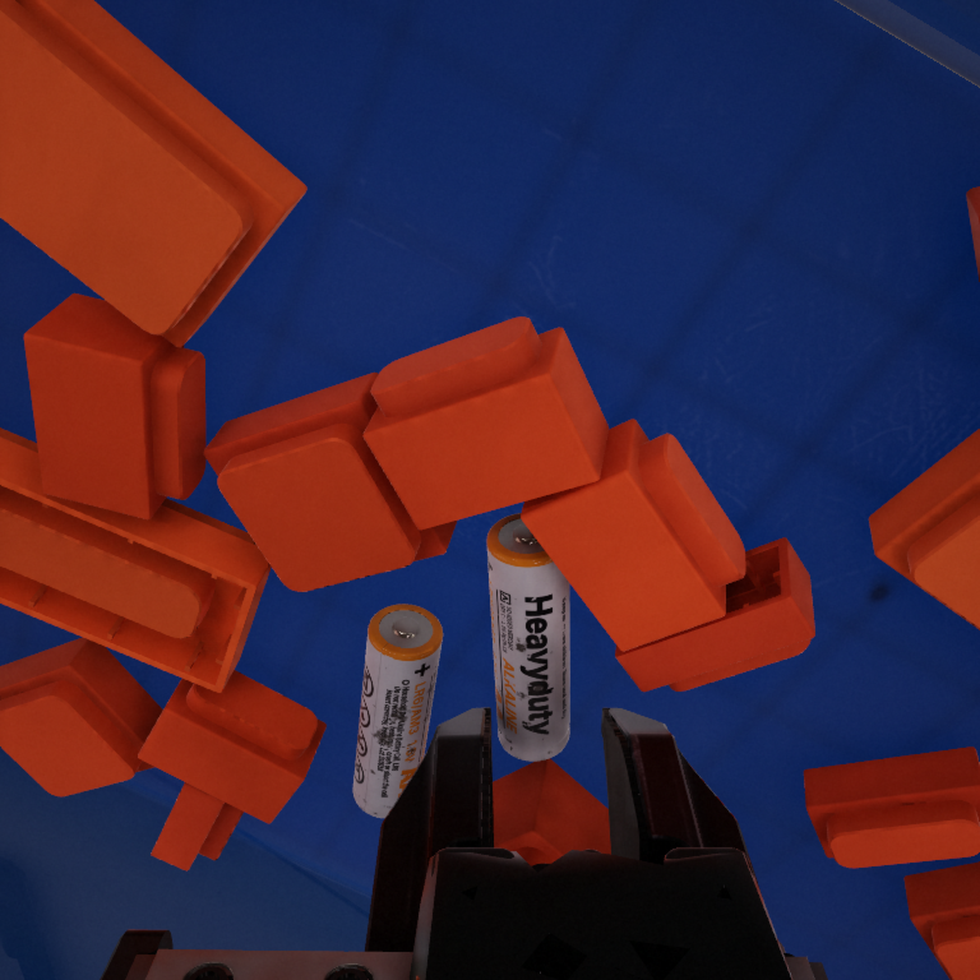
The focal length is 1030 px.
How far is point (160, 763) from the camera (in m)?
0.214
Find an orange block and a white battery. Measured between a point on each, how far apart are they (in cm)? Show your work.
Orange block: at (461, 440), depth ≈ 15.3 cm
White battery: at (545, 661), depth ≈ 18.0 cm
Difference in the image plane ≈ 4.0 cm
Depth difference = 18.0 − 15.3 = 2.7 cm
Total distance = √(difference in the image plane² + depth difference²) = √(4.0² + 2.7²) = 4.8 cm
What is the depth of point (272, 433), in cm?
16.6
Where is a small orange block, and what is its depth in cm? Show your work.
Pixel: (740, 638)
Opposite edges: (655, 688), (810, 575)
Apparent span = √((810 − 655)² + (688 − 575)²) = 192 px
True span ≈ 3.2 cm
Distance = focal length × true span / apparent span = 1030 × 3.2 / 192 = 17.2 cm
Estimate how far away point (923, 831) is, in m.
0.185
